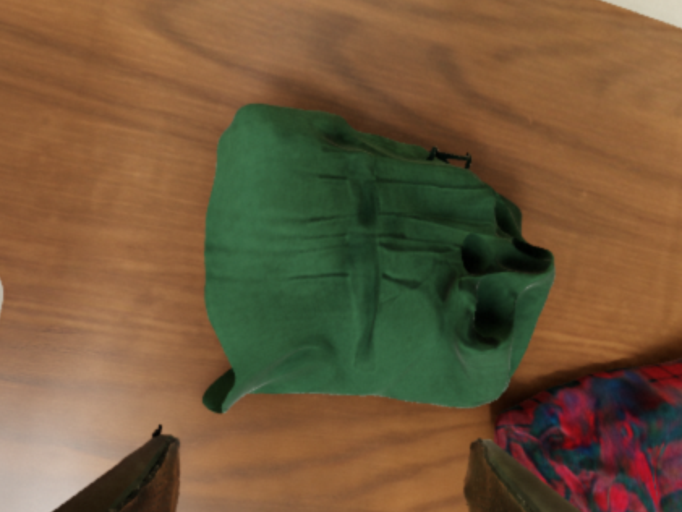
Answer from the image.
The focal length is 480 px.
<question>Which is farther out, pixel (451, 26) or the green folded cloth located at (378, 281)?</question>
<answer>Pixel (451, 26).</answer>
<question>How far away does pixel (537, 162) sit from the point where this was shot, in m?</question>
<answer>0.32 m.</answer>
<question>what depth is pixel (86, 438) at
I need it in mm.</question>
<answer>250 mm.</answer>
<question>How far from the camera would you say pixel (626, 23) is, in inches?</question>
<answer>14 in.</answer>
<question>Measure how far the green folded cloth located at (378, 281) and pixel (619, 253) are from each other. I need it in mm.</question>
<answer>192 mm.</answer>
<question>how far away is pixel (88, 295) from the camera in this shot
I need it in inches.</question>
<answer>10 in.</answer>
